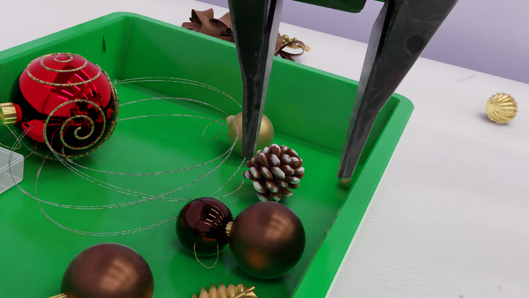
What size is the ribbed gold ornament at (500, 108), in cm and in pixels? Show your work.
Real size ~ 3.1 cm
Opposite edges: (485, 108), (518, 108)
Size in pixels = 518 - 485 = 33 px
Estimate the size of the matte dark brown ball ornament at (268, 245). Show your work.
Real size ~ 3.9 cm
Opposite edges: (254, 202), (279, 276)
Size in pixels = sqrt((279 - 254)**2 + (276 - 202)**2) = 78 px
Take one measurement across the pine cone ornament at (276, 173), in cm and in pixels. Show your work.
Real size ~ 3.5 cm
Opposite edges: (259, 149), (292, 195)
Size in pixels = sqrt((292 - 259)**2 + (195 - 149)**2) = 57 px
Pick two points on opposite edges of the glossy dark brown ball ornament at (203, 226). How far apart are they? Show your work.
Real size ~ 3.1 cm
Opposite edges: (197, 255), (210, 197)
Size in pixels = sqrt((210 - 197)**2 + (255 - 197)**2) = 59 px
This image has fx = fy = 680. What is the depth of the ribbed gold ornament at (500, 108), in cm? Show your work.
Distance from the camera = focal length * real size / size in pixels = 680 * 3.1 / 33 = 63.9 cm
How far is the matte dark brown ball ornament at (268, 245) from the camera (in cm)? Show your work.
Distance from the camera = focal length * real size / size in pixels = 680 * 3.9 / 78 = 34.0 cm
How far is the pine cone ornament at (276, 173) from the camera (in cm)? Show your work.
Distance from the camera = focal length * real size / size in pixels = 680 * 3.5 / 57 = 41.8 cm
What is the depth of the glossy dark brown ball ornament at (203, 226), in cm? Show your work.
Distance from the camera = focal length * real size / size in pixels = 680 * 3.1 / 59 = 35.7 cm
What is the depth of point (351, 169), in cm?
30.6
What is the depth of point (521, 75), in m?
0.884
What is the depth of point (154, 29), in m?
0.537
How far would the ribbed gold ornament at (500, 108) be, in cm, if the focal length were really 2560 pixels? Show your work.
Distance from the camera = focal length * real size / size in pixels = 2560 * 3.1 / 33 = 240.5 cm
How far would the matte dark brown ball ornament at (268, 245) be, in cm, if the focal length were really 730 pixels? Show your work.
Distance from the camera = focal length * real size / size in pixels = 730 * 3.9 / 78 = 36.5 cm
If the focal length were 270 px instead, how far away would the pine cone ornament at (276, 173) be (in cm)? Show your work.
Distance from the camera = focal length * real size / size in pixels = 270 * 3.5 / 57 = 16.6 cm
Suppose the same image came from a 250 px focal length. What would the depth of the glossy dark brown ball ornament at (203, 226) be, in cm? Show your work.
Distance from the camera = focal length * real size / size in pixels = 250 * 3.1 / 59 = 13.1 cm
